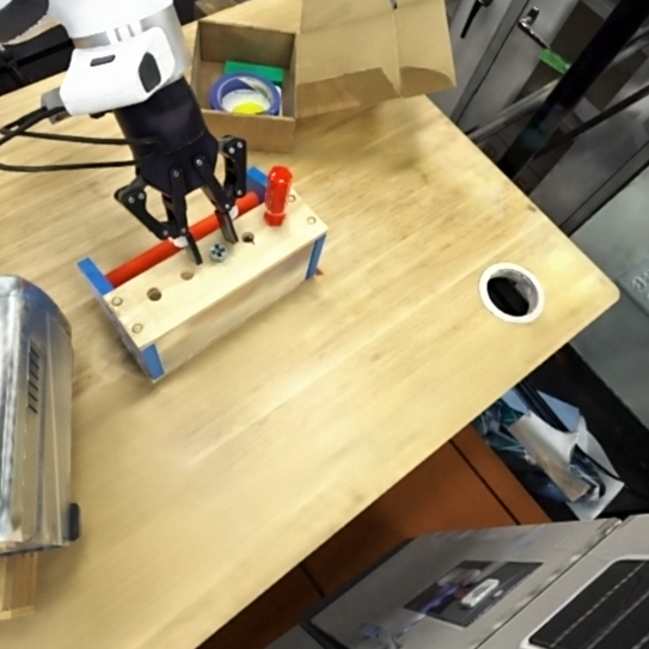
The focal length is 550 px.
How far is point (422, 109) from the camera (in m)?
0.88
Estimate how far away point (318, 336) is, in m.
0.70
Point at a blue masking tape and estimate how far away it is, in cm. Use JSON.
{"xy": [267, 89], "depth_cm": 81.0}
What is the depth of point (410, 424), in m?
0.67
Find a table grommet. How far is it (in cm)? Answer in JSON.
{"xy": [533, 287], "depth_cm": 77.2}
